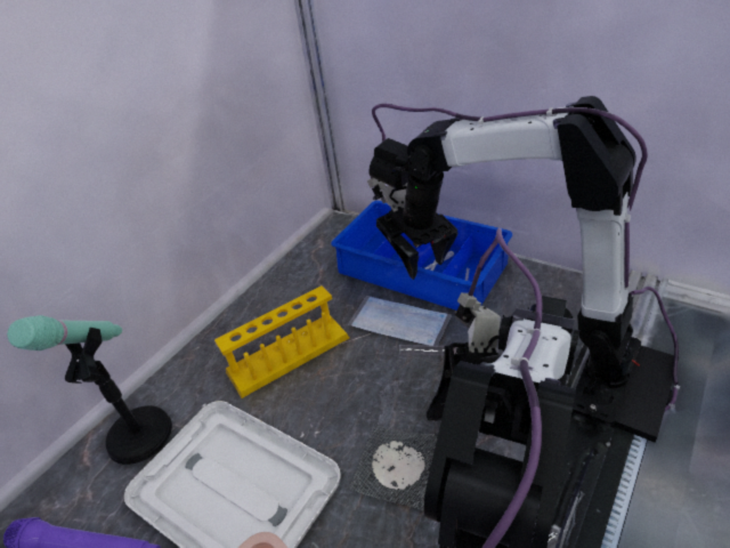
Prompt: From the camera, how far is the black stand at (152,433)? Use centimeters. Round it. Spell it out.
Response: ninety-two centimetres

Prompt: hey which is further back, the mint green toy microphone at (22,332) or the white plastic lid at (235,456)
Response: the white plastic lid

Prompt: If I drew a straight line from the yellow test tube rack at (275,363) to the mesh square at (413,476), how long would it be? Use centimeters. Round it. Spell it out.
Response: thirty-four centimetres

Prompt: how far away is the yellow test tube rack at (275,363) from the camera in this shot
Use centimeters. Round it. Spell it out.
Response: one hundred one centimetres

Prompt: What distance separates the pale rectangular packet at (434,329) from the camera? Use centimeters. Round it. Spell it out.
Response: one hundred four centimetres

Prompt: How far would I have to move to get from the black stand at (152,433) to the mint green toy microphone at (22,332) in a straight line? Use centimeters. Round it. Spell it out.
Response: thirty-three centimetres

